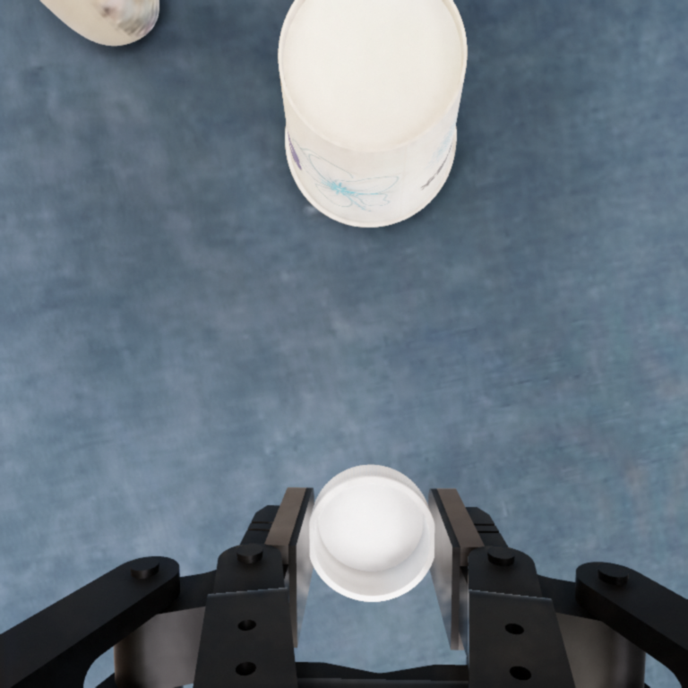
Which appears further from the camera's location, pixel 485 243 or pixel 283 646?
pixel 485 243

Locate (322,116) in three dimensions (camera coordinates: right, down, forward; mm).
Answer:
(-6, -67, 165)

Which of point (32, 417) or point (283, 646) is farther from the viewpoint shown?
point (32, 417)

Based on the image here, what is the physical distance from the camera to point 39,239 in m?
0.252

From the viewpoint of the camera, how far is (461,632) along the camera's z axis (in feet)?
0.368

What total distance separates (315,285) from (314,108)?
0.094 m

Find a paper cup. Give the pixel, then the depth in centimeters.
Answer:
[390,104], 16.4 centimeters

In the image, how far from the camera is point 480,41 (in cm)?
23.8

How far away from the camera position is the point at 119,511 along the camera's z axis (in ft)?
0.855

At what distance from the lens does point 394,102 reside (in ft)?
0.539

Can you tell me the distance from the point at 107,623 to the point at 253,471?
0.171 metres

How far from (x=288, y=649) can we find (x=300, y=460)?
0.184 meters

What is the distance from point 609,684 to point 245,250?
203 mm

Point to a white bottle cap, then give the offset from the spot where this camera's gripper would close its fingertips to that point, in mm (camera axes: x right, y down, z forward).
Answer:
(348, 539), offset (-6, 4, 7)

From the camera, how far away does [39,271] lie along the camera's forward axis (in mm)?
253

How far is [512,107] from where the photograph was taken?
0.240 m

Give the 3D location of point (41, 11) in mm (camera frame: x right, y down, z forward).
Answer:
(-131, -144, 244)

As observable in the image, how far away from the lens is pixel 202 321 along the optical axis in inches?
9.93
